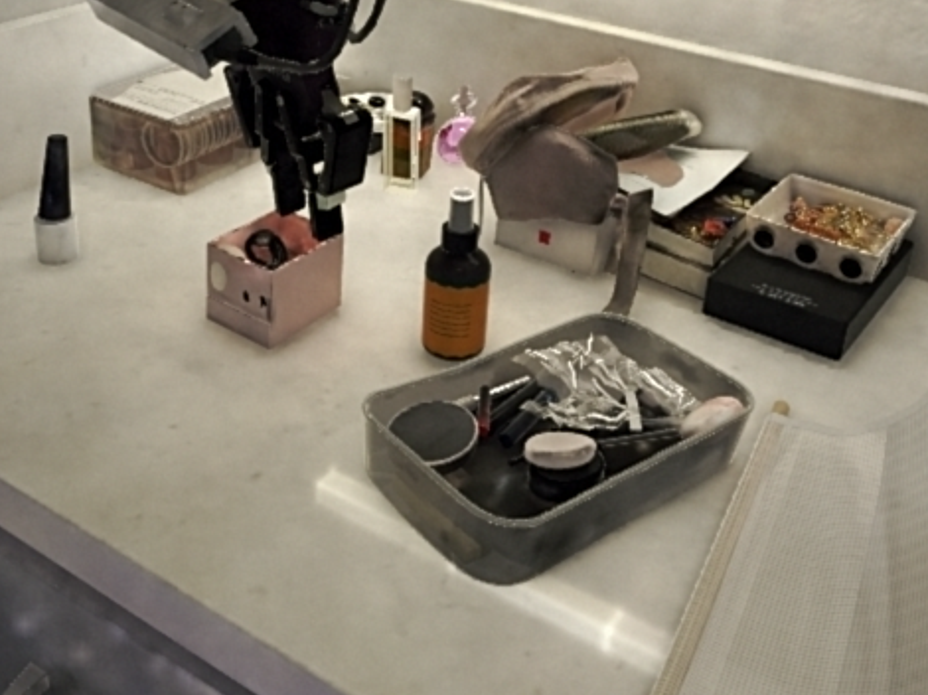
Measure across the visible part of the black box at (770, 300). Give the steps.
Physical span ≈ 15.6 cm
Edge pixels: (703, 302), (888, 299)
Span in the image = √((888 - 703)² + (302 - 299)²) = 185 px
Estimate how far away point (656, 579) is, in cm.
62.8
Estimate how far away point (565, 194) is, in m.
0.895
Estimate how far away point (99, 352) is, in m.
0.804
